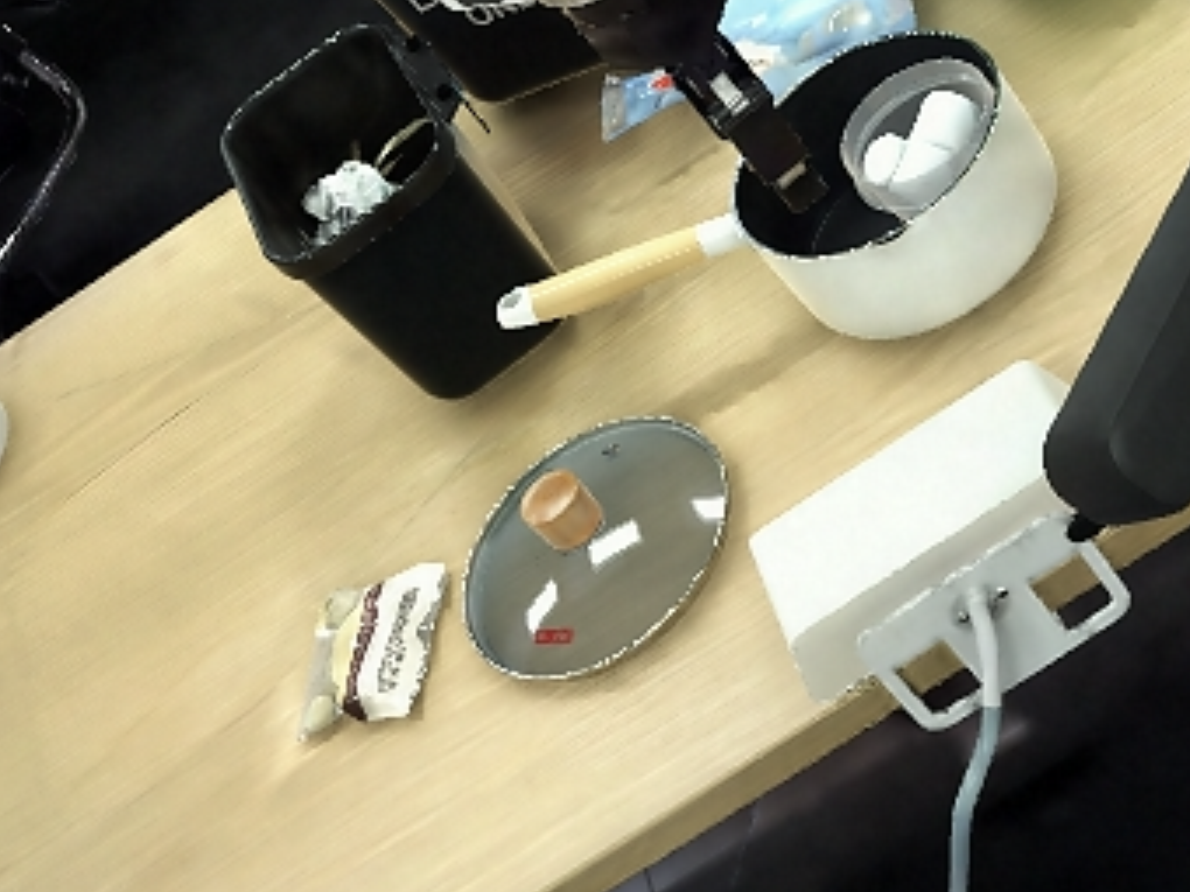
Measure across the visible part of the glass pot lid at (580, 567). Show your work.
Real span: about 17.0 cm
Opposite edges: (486, 662), (710, 439)
Span in pixels = sqrt((710 - 486)^2 + (662 - 439)^2) = 316 px
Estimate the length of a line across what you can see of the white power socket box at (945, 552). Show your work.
Real span: about 13.5 cm
Opposite edges: (880, 451), (1027, 678)
Span in pixels = sqrt((1027 - 880)^2 + (678 - 451)^2) = 270 px
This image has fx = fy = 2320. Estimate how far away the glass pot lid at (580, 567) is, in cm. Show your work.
Distance = focal length * real span / span in pixels = 2320 * 17.0 / 316 = 124.8 cm
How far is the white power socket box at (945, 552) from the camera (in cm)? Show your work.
Distance = focal length * real span / span in pixels = 2320 * 13.5 / 270 = 116.0 cm
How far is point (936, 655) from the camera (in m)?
1.13
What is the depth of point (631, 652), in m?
1.21
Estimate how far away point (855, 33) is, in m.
1.38
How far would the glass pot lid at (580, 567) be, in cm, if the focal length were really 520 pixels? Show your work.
Distance = focal length * real span / span in pixels = 520 * 17.0 / 316 = 28.0 cm
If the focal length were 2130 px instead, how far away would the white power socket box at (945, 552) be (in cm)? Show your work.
Distance = focal length * real span / span in pixels = 2130 * 13.5 / 270 = 106.5 cm
